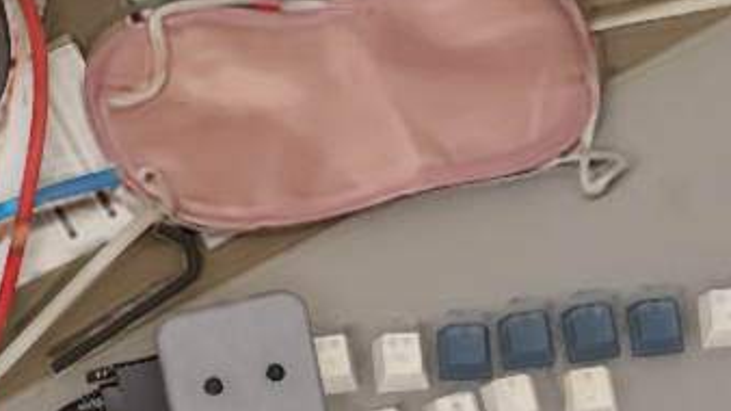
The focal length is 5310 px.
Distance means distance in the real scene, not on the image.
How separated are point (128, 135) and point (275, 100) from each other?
0.052 m

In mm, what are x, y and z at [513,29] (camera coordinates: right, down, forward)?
(51, -61, 1845)

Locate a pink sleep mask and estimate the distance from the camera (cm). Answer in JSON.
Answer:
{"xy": [275, 102], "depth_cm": 183.1}

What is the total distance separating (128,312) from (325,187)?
81 mm

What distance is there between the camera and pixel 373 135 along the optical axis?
1830mm

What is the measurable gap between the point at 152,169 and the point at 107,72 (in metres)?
0.039

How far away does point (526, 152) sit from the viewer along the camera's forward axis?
6.016 ft

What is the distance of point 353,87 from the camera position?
183.4 centimetres

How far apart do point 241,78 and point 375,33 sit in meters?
0.050

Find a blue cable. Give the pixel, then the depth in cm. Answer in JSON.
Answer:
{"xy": [11, 206], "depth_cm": 181.4}

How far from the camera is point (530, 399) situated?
5.922 feet

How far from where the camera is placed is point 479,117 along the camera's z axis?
183.4 cm

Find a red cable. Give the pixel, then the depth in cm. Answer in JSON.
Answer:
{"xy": [42, 83], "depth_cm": 182.6}

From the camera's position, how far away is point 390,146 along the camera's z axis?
182.9 centimetres

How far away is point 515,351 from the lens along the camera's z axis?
71.21 inches

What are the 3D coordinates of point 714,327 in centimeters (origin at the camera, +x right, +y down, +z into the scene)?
(11.9, 4.2, 181.6)

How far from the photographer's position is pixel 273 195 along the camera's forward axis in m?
1.822
